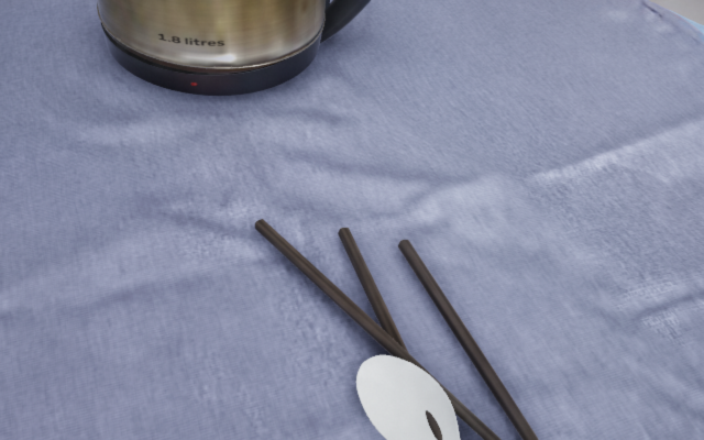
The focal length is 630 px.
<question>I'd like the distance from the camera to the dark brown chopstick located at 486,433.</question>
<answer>Roughly 0.27 meters</answer>
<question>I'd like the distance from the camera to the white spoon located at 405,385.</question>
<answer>Roughly 0.29 meters</answer>
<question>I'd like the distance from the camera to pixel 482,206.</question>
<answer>Roughly 0.39 meters</answer>
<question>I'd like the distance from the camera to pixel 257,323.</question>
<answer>Roughly 0.32 meters</answer>
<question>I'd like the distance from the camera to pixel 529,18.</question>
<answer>Roughly 0.55 meters</answer>
